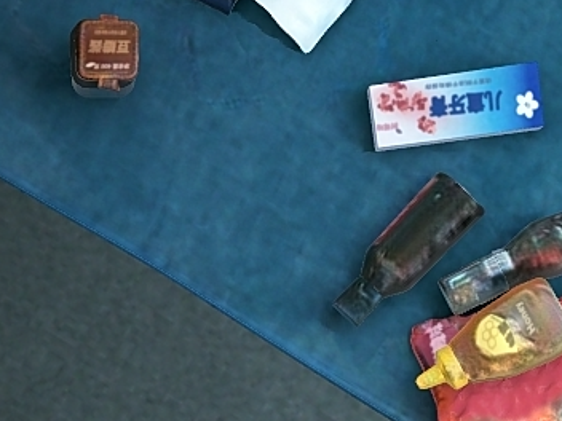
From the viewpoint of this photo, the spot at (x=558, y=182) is 14.7 ft away.
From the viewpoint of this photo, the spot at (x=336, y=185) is 14.7 ft away.
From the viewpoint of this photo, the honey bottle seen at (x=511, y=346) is 14.5 ft away.
